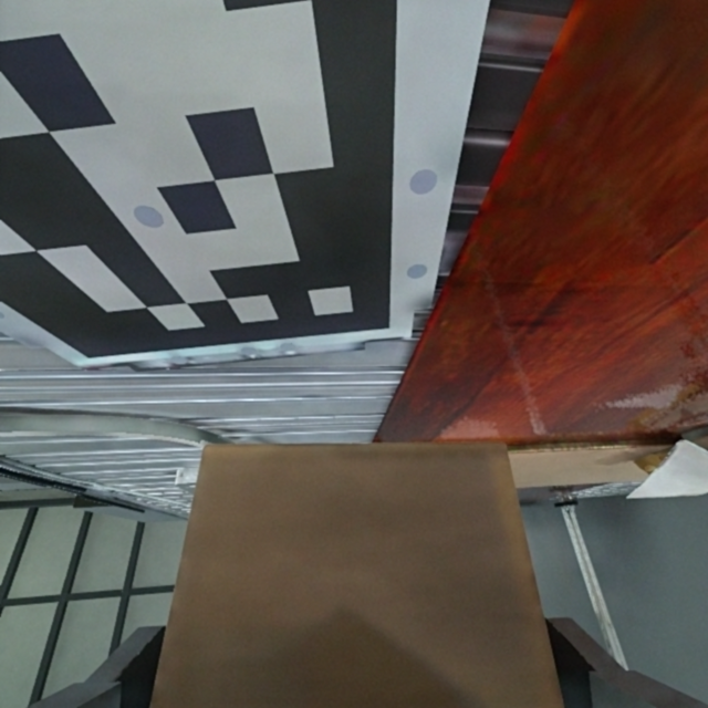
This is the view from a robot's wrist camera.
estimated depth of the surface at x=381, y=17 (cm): 7
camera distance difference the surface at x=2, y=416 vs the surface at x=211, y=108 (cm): 14
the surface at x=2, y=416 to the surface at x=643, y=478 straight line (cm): 93
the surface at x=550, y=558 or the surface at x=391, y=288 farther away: surface at x=550, y=558
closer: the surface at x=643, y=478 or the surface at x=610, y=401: surface at x=610, y=401
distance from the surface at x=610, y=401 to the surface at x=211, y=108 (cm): 34
